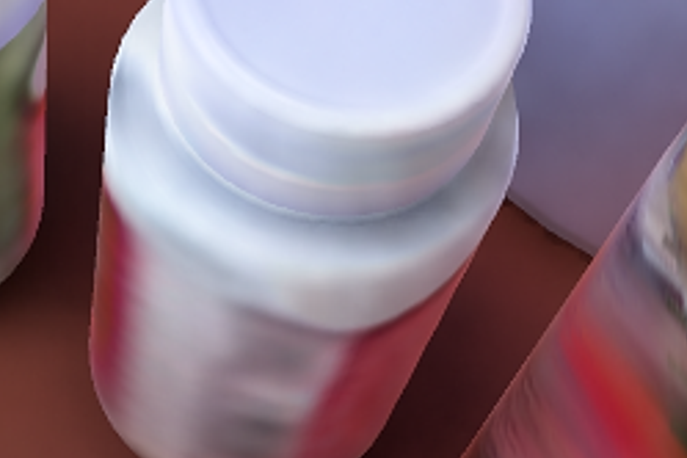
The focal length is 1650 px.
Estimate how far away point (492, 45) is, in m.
0.16
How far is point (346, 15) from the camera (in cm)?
16.3
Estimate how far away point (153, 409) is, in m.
0.22
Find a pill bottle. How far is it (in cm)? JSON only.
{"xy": [296, 133], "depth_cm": 15.9}
